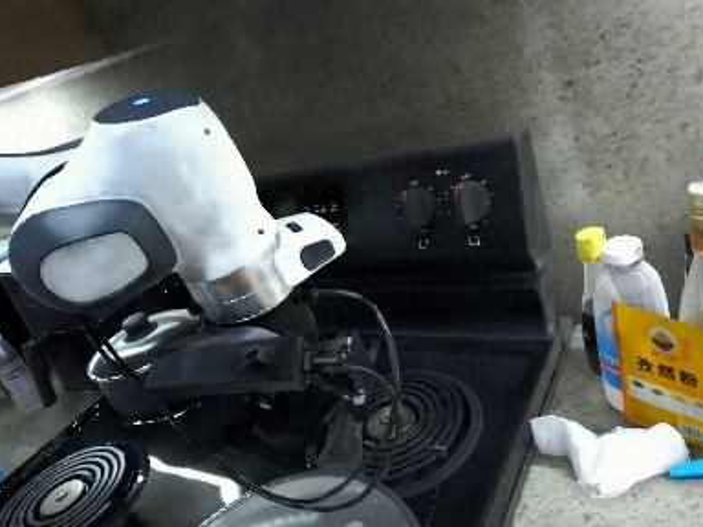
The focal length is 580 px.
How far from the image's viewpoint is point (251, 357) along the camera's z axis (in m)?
0.42

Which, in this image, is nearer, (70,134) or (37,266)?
(37,266)

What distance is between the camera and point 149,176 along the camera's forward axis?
396mm

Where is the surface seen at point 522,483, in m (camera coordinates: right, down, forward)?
(0.198, 0.254, 0.658)

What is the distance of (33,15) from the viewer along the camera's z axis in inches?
38.88

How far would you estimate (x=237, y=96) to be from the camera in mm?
993

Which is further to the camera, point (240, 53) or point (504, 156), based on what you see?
point (240, 53)

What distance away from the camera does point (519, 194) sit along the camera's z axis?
688 millimetres

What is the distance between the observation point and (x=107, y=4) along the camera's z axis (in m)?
1.03

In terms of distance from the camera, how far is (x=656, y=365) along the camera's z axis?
1.990 ft

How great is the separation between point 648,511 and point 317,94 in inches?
28.02

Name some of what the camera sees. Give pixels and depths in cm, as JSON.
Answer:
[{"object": "spray bottle", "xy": [17, 372], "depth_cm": 118.6}, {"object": "crumpled white paper towel", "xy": [617, 449], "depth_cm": 60.2}, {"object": "yellow spice bag", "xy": [689, 379], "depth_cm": 58.1}, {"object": "clear vinegar bottle", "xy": [625, 257], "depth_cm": 61.5}]

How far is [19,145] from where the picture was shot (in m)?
1.40

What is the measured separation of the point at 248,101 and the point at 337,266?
1.099 ft

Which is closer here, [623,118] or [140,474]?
[623,118]

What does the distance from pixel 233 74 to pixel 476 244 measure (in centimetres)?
51.8

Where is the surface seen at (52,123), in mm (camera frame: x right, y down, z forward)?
(-651, -305, 1290)

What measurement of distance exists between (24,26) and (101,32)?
0.437ft
